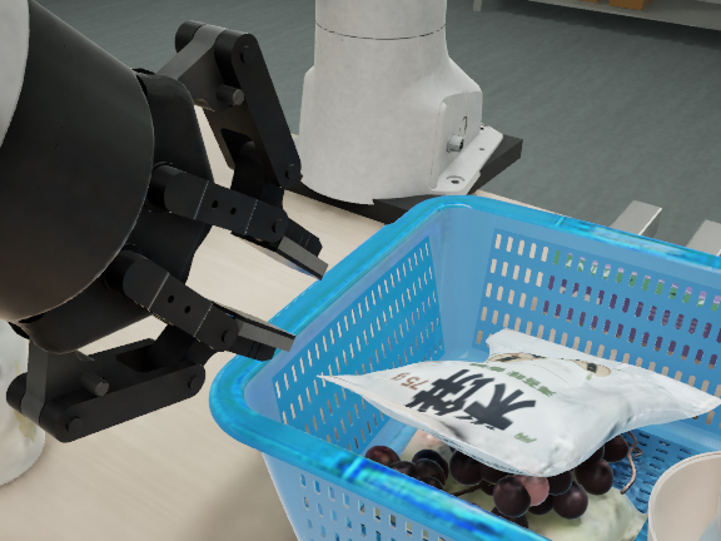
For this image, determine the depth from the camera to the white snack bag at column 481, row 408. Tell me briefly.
41.6 cm from the camera.
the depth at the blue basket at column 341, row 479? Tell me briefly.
Estimated at 34.2 cm.
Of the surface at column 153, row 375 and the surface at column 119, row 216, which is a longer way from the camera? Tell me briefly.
The surface at column 153, row 375 is deeper.
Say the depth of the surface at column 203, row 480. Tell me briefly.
Somewhere near 48.3 cm.
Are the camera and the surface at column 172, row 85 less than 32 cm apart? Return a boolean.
true
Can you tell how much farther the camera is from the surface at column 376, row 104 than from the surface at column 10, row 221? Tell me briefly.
Around 53.8 cm deeper.
